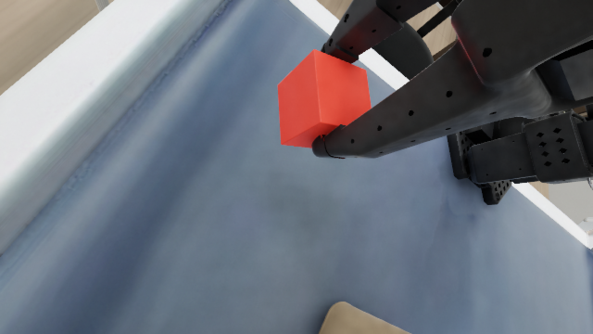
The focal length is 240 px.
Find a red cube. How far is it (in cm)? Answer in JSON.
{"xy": [313, 113], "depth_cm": 8.8}
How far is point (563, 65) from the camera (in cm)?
4.1
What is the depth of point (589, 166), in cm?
17.4
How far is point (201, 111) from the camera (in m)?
0.159
